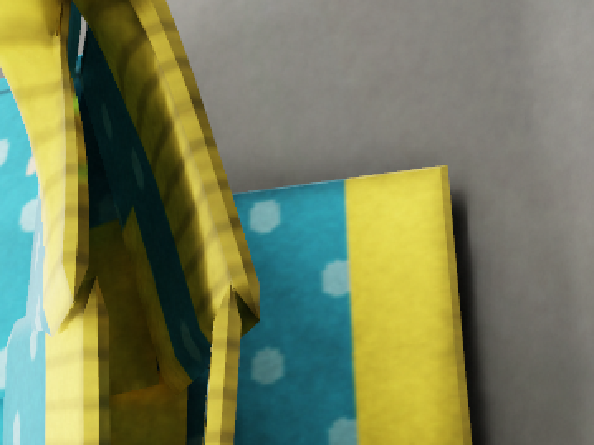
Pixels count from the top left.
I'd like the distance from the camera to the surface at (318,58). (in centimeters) 27.7 centimeters.
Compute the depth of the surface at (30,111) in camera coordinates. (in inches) 6.7 inches.
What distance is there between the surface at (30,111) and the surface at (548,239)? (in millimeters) 119 millimeters.
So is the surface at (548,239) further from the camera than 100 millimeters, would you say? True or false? True.
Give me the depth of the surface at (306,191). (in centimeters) 25.6 centimeters.
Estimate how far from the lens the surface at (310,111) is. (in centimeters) 27.4 centimeters.
